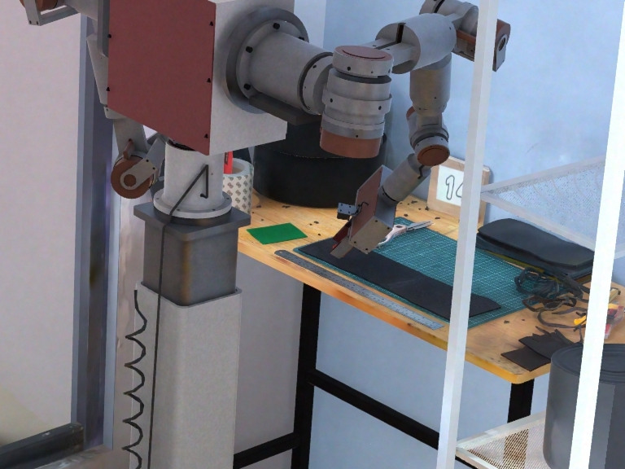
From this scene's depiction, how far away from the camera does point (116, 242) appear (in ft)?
14.33

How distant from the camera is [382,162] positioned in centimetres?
445.6

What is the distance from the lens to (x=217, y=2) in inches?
135.59

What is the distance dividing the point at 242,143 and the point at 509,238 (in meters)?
0.81

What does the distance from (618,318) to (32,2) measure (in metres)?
1.20

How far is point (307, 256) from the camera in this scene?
4.15m

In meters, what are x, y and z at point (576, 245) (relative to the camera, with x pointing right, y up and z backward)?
(0.510, -0.021, -4.179)

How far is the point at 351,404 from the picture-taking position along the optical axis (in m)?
4.69

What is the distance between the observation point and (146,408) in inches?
151.47

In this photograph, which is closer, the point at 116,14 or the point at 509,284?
the point at 116,14

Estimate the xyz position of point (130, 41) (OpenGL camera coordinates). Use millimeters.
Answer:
(-305, 323, -3632)

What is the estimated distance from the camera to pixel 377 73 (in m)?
3.30

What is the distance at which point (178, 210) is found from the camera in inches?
145.01

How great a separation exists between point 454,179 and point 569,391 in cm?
87.5

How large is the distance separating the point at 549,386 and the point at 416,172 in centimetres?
51.1

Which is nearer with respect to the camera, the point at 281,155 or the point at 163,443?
the point at 163,443
